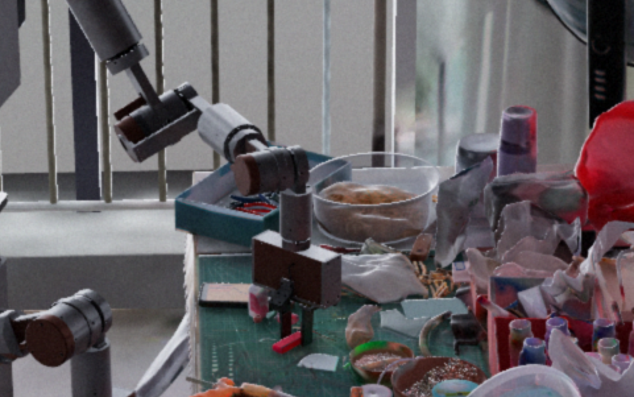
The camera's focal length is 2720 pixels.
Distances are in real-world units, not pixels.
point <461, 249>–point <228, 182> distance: 0.48 m
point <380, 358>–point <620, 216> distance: 0.63 m
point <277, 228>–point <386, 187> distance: 0.25 m
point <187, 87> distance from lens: 4.53 m
